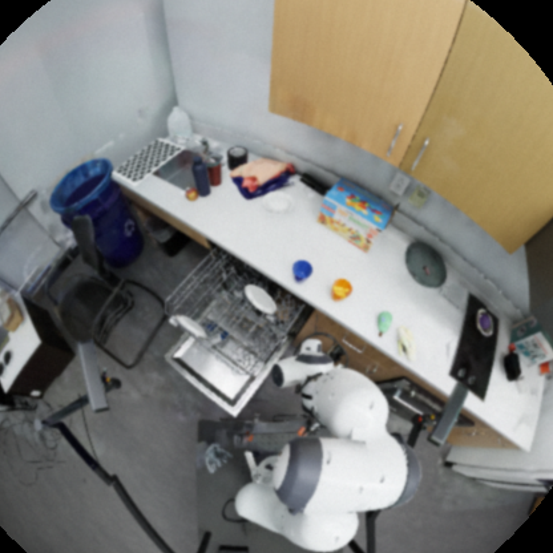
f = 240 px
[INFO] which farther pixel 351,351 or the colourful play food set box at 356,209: pixel 351,351
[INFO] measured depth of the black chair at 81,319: 119 cm
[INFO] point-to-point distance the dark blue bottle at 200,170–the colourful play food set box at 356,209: 71 cm
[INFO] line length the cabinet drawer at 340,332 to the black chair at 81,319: 153 cm
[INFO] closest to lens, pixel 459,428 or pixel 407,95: pixel 407,95
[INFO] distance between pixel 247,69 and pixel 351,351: 149 cm
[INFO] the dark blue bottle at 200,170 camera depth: 100 cm
